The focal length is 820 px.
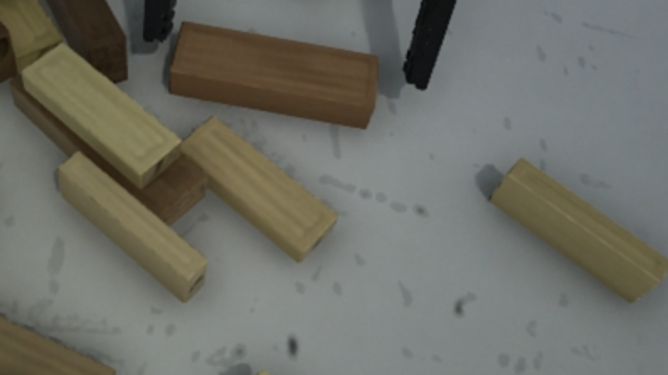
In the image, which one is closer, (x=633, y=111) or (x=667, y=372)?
(x=667, y=372)

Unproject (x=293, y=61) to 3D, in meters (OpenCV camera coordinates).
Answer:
(-0.013, -0.041, 0.265)

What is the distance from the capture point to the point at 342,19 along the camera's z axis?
0.972 ft

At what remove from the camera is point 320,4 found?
29.8 cm

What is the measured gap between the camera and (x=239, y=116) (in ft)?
0.87

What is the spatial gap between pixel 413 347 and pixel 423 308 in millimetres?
13

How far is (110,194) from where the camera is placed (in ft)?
0.73

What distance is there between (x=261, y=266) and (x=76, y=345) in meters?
0.06

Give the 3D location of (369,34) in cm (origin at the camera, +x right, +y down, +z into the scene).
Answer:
(1.2, -5.5, 29.5)

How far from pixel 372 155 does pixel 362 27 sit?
5.4 cm

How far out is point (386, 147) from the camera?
0.890 feet

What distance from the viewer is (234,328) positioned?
0.753 ft

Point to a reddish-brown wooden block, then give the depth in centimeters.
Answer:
(291, 66), 26.4 centimeters

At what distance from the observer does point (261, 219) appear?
0.24m

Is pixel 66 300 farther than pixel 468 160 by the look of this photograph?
No

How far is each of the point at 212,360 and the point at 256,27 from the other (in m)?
0.12

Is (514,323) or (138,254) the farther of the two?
(514,323)

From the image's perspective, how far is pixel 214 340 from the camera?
227 millimetres
